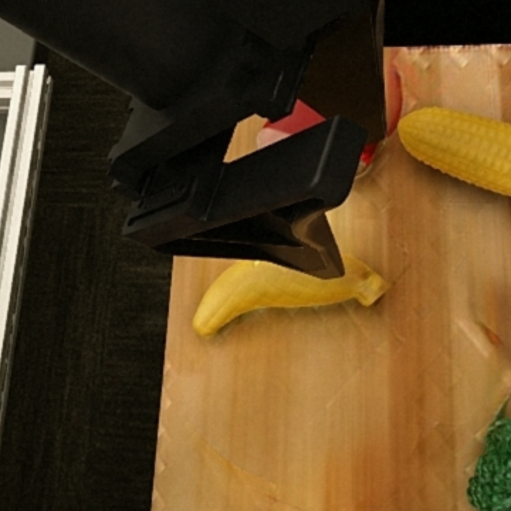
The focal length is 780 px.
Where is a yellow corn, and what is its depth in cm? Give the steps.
Pixel: (437, 145)
Opposite edges: (480, 185), (501, 122)
Size in pixels = sqrt((501 - 480)^2 + (185 - 122)^2) = 66 px
Actual size ≈ 3.4 cm
Depth = focal length * actual size / size in pixels = 780 * 3.4 / 66 = 40.2 cm
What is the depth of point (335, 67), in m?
0.279
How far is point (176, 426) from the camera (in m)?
0.399
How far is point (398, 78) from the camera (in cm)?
45.0
